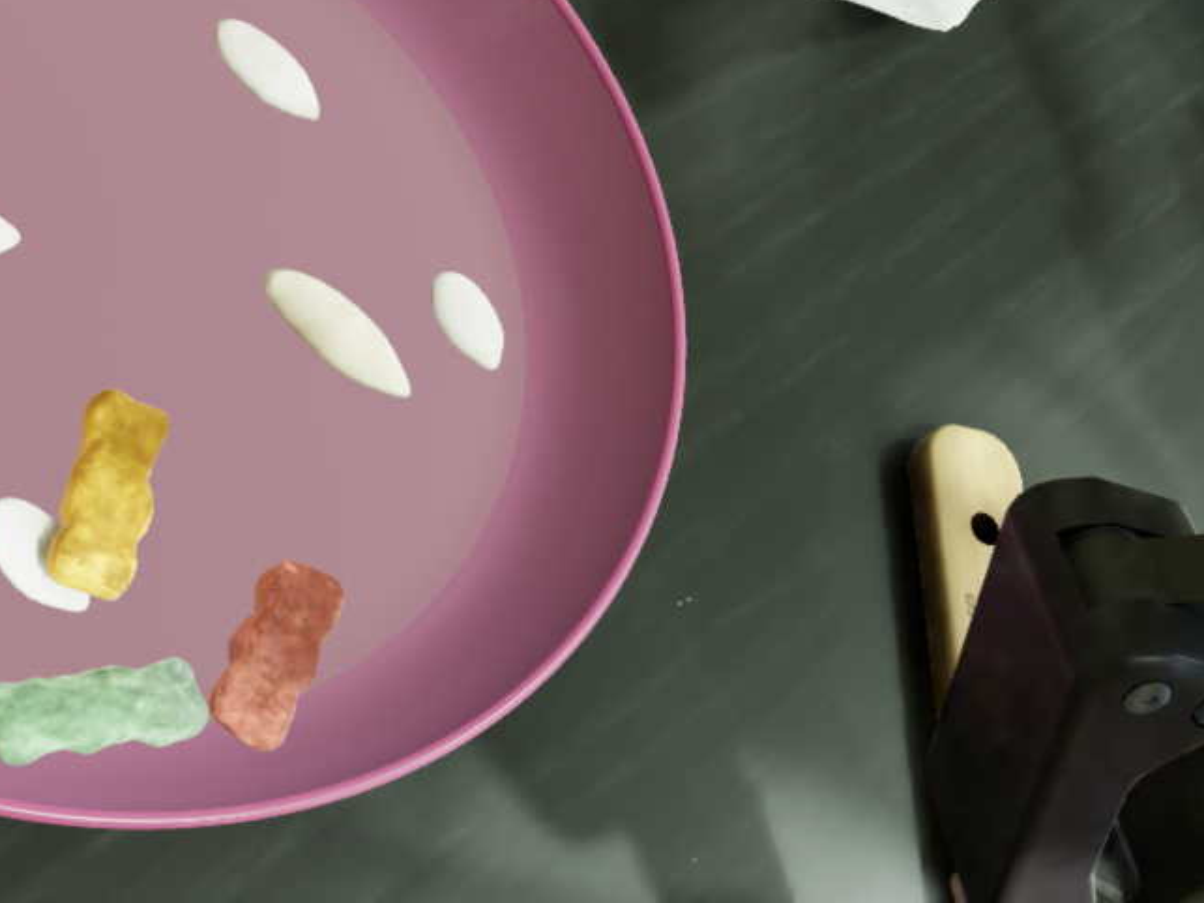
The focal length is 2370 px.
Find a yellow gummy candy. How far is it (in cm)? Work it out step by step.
Pixel: (124, 458)
Endpoints: (67, 483), (153, 505)
Span in the image = √((153 - 67)² + (505 - 483)²) = 89 px
Real span ≈ 1.2 cm
Distance = focal length × real span / span in the image = 2370 × 1.2 / 89 = 32.0 cm
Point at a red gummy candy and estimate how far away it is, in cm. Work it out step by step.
Pixel: (268, 649)
Endpoints: (232, 634), (315, 672)
Span in the image = √((315 - 232)² + (672 - 634)²) = 91 px
Real span ≈ 1.2 cm
Distance = focal length × real span / span in the image = 2370 × 1.2 / 91 = 31.3 cm
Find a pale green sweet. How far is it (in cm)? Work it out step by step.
Pixel: (12, 710)
Endpoints: (86, 671), (96, 750)
Span in the image = √((96 - 86)² + (750 - 671)²) = 80 px
Real span ≈ 1.1 cm
Distance = focal length × real span / span in the image = 2370 × 1.1 / 80 = 32.6 cm
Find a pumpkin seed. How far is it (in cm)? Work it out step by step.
Pixel: (4, 523)
Endpoints: (8, 498), (53, 606)
Span in the image = √((53 - 8)² + (606 - 498)²) = 117 px
Real span ≈ 1.6 cm
Distance = focal length × real span / span in the image = 2370 × 1.6 / 117 = 32.4 cm
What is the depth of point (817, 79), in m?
0.449
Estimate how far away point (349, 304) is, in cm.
36.5
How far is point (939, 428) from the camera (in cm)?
41.4
